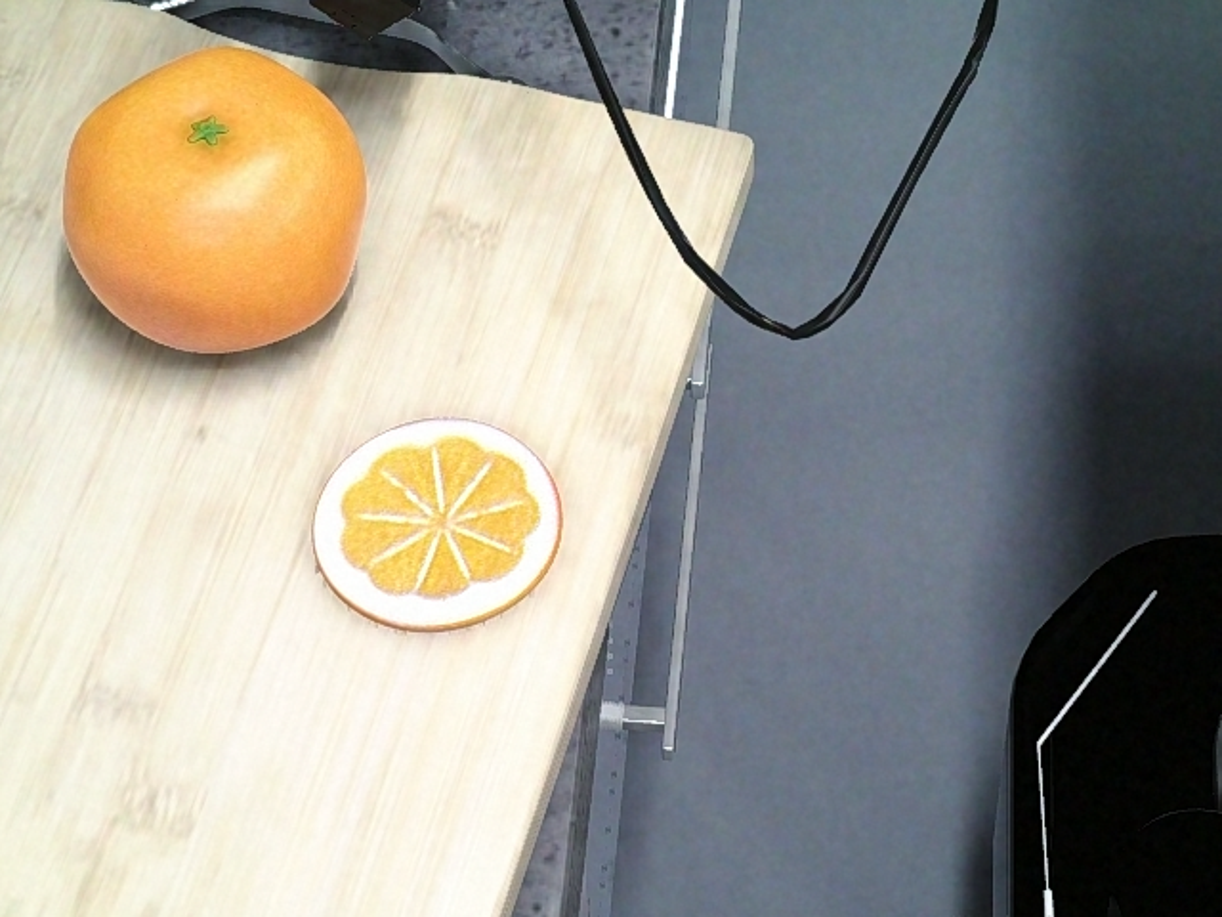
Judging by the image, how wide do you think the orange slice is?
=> Approx. 0.058 m.
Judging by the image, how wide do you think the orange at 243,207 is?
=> Approx. 0.071 m.
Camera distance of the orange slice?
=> Approx. 0.840 m.
